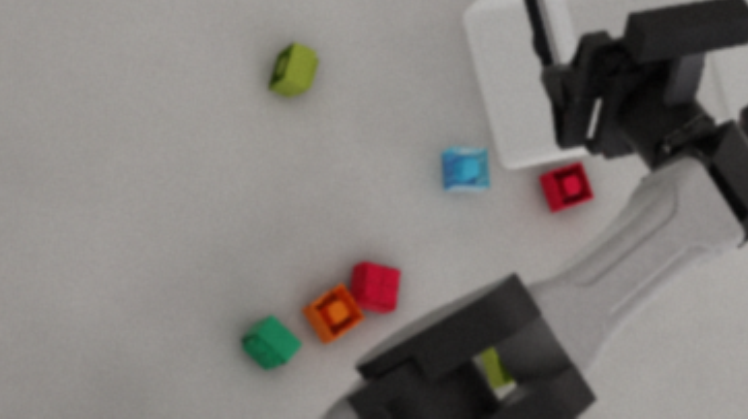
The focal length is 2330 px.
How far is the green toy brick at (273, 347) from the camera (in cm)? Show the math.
Actual size: about 3.8 cm
Endpoints: (252, 326), (287, 361)
Apparent size = sqrt((287 - 252)^2 + (361 - 326)^2) = 49 px
Distance = focal length * actual size / apparent size = 2330 * 3.8 / 49 = 180.7 cm
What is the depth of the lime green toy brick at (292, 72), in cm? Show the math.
Actual size: about 4.3 cm
Endpoints: (285, 96), (302, 45)
Apparent size = sqrt((302 - 285)^2 + (96 - 45)^2) = 54 px
Distance = focal length * actual size / apparent size = 2330 * 4.3 / 54 = 185.5 cm
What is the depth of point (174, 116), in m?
1.763
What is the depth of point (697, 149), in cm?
151.6
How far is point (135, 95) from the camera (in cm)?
175.2
